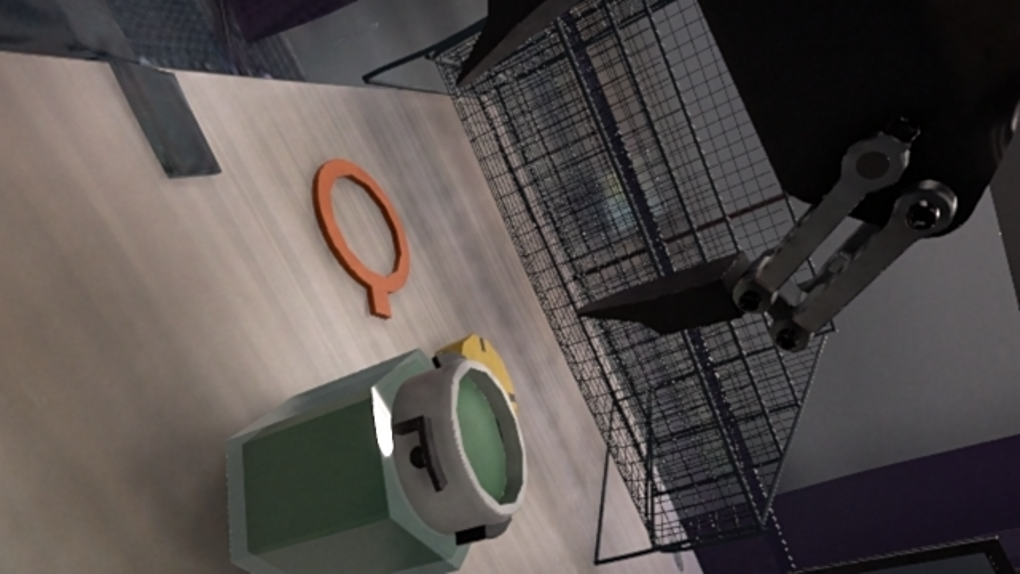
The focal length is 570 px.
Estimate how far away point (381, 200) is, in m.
0.299
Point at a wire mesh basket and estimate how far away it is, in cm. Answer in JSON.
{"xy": [445, 47], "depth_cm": 32.3}
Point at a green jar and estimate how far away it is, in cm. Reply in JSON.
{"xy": [321, 487], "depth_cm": 14.7}
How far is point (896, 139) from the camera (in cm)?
11.1
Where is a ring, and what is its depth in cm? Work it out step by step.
Location: (354, 267)
Opposite edges: (322, 165), (399, 290)
Span in pixels = √((399 − 322)² + (290 − 165)²) = 147 px
True span ≈ 6.8 cm
Depth = focal length × true span / span in pixels = 570 × 6.8 / 147 = 26.4 cm
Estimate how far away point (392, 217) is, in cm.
30.3
